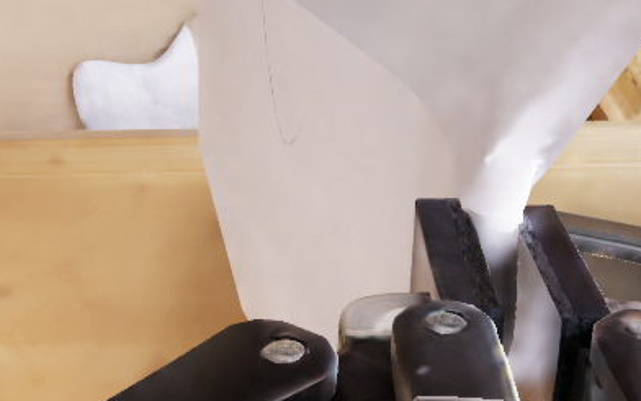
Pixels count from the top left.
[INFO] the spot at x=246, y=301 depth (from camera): 397 millimeters
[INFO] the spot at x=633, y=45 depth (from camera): 173 millimeters
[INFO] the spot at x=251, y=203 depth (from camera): 328 millimeters
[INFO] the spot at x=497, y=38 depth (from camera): 199 millimeters
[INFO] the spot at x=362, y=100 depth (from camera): 236 millimeters
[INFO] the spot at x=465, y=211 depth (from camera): 161 millimeters
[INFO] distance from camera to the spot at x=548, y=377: 140 millimeters
